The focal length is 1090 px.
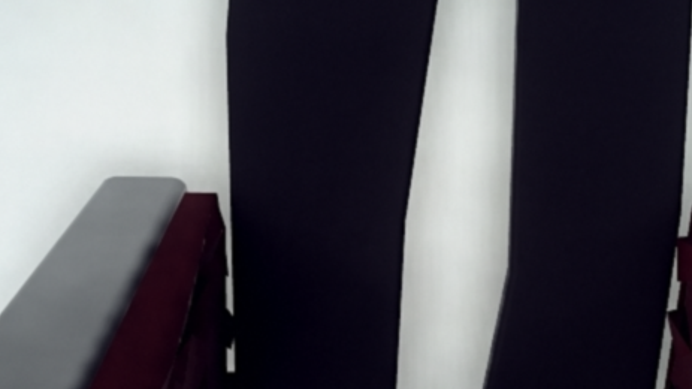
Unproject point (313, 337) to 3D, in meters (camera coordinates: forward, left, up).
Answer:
(0.071, 0.002, -0.009)

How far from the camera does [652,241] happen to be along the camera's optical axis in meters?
0.068

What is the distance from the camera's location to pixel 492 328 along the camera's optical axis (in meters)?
0.098

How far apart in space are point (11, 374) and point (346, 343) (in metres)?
0.028

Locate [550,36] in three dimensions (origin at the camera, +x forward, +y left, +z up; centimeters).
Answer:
(6.5, -1.2, 0.9)

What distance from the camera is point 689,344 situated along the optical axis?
0.220 feet

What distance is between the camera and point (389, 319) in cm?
7.0

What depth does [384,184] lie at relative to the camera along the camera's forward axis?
0.222ft

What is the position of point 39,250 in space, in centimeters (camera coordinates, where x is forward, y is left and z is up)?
(9.9, 2.8, -0.5)

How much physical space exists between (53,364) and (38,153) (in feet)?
0.169

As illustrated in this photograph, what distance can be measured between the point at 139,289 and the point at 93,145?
4.2 centimetres

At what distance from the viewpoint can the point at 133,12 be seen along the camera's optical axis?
0.092 metres

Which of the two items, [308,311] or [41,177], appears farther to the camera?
[41,177]

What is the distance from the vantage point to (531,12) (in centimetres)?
6.5

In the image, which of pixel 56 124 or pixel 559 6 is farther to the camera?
pixel 56 124

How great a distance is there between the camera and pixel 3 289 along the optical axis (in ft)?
0.328

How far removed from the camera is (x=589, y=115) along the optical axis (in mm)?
66

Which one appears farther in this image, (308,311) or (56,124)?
(56,124)

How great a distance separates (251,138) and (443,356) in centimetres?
4.0

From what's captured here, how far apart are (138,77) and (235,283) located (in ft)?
0.100
